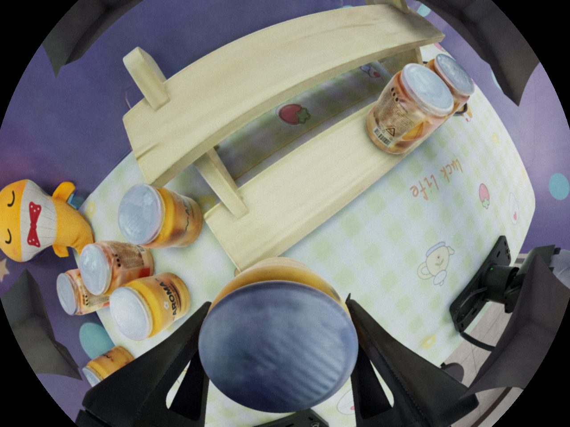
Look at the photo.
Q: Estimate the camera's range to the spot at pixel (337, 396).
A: 21.1 centimeters
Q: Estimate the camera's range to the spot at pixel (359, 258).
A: 23.7 centimeters
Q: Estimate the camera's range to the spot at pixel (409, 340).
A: 22.2 centimeters
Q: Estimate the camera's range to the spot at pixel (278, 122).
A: 25.7 centimeters
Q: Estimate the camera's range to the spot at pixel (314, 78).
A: 12.5 centimeters
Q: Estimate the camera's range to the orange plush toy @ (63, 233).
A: 17.8 centimeters
